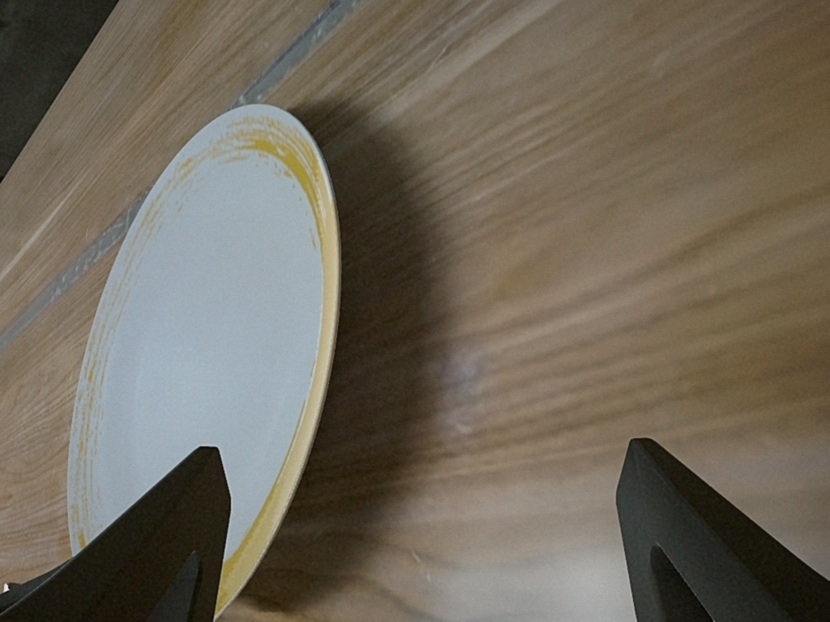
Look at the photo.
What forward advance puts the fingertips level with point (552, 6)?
18.8 centimetres
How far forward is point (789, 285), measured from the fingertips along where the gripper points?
6.9 centimetres
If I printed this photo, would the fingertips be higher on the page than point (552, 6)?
no
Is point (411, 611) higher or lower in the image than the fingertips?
lower
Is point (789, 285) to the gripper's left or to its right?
right
